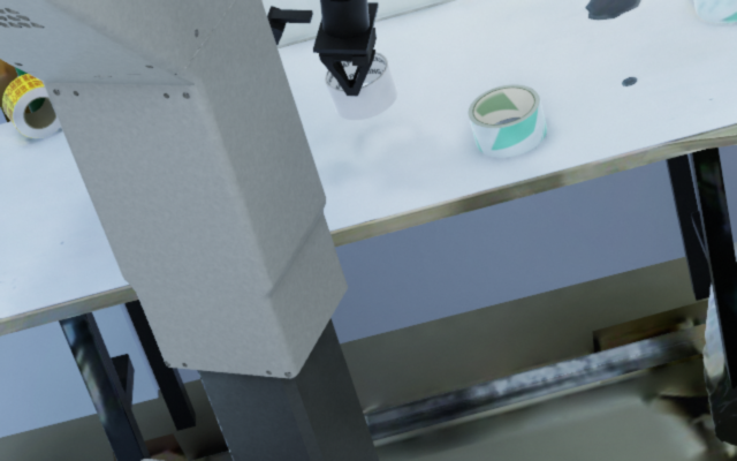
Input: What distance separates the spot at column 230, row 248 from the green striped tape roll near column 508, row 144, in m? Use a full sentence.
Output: The segment joining the spot at column 230, row 248 and the green striped tape roll near column 508, row 144 has a length of 0.57 m.
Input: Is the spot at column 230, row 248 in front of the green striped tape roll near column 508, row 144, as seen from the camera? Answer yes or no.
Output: Yes.
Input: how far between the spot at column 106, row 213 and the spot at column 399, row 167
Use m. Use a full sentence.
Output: Measured point to point, the spot at column 106, row 213 and the spot at column 399, row 167 are 0.57 m apart.
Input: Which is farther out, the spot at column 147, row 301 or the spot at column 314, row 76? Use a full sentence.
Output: Given the spot at column 147, row 301 and the spot at column 314, row 76, the farther one from the lens is the spot at column 314, row 76.
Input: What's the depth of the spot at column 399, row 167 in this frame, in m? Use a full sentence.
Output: Seen from the camera, the spot at column 399, row 167 lies at a depth of 2.71 m.
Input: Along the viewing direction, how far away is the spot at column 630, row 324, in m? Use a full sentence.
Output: The z-distance from the camera to the spot at column 630, row 324 is 3.20 m.
